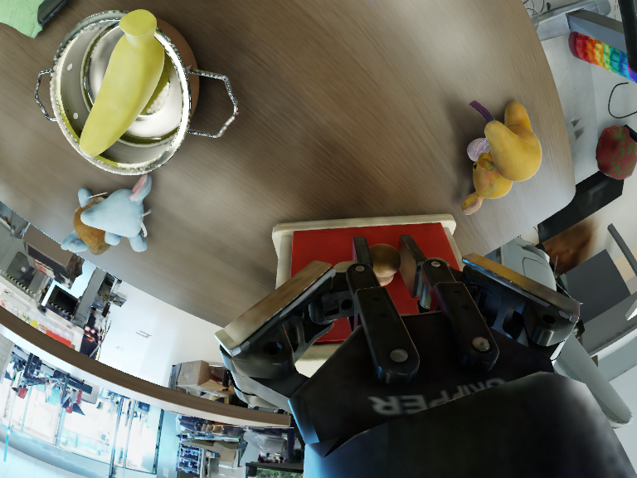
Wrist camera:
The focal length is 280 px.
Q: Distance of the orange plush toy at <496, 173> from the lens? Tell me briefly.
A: 146mm or so.
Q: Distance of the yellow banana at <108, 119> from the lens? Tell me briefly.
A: 116mm or so.
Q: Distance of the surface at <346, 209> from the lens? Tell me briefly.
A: 209mm or so.
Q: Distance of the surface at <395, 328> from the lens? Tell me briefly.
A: 79mm or so.
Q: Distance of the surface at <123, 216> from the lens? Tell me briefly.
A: 174mm or so.
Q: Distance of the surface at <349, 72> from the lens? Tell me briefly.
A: 134mm or so.
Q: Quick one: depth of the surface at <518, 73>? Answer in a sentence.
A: It's about 121mm away.
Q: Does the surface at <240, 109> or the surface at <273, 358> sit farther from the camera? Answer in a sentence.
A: The surface at <240, 109> is farther.
